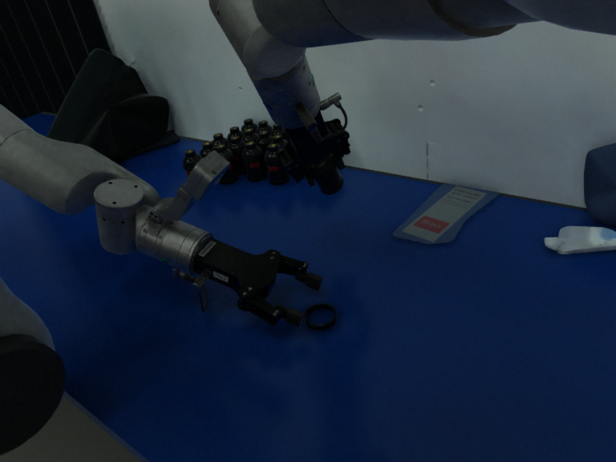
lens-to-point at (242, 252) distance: 0.598 m
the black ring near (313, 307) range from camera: 0.594 m
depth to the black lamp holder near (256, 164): 0.907 m
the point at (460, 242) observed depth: 0.674 m
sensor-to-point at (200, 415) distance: 0.492 m
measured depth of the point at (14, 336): 0.413 m
